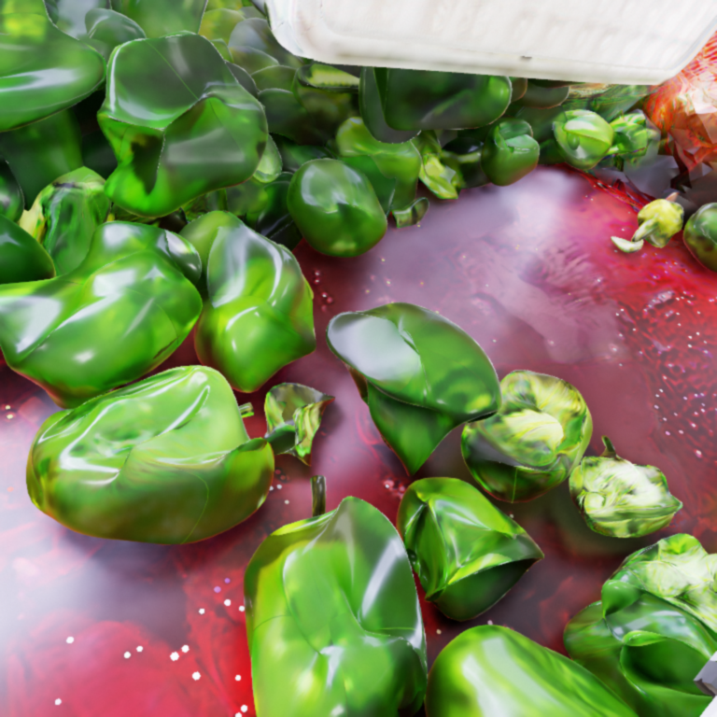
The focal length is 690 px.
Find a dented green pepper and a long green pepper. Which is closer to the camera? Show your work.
Dented green pepper: at (311, 657), depth ≈ 29.5 cm
Long green pepper: at (139, 287), depth ≈ 37.4 cm
Compare the depths: 29.5 < 37.4
Answer: dented green pepper
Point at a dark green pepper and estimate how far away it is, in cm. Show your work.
Pixel: (415, 407)
Endpoints: (370, 309), (456, 427)
Apparent span = sqrt((456 - 370)^2 + (427 - 309)^2) = 146 px
Real span ≈ 9.1 cm
Distance from the camera = focal length * real span / apparent span = 690 * 9.1 / 146 = 43.0 cm
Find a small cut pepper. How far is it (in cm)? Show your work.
Pixel: (627, 509)
Endpoints: (580, 464), (662, 528)
Apparent span = sqrt((662 - 580)^2 + (528 - 464)^2) = 104 px
Real span ≈ 6.3 cm
Distance from the camera = focal length * real span / apparent span = 690 * 6.3 / 104 = 41.8 cm
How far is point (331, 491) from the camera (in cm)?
42.4
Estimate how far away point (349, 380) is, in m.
0.495
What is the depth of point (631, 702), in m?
0.336
